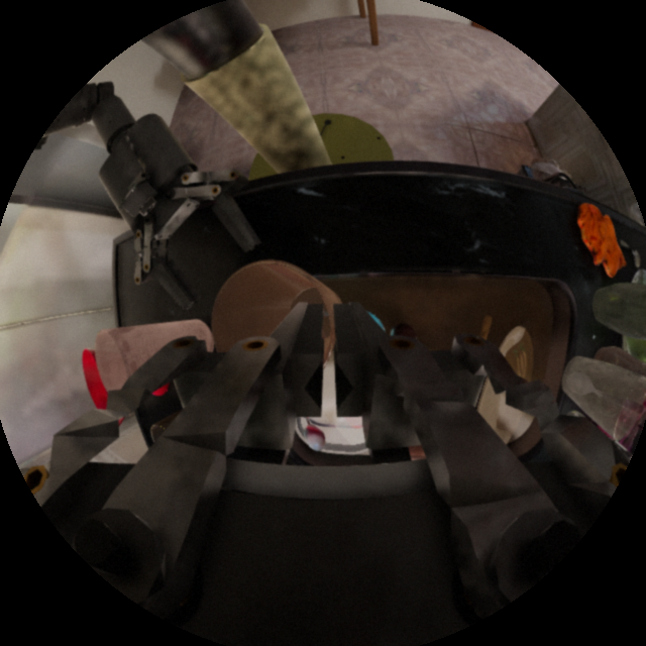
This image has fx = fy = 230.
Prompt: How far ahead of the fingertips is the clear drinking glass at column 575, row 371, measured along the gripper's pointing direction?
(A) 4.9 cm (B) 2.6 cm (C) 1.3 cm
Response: A

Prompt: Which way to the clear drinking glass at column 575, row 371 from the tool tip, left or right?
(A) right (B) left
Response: A

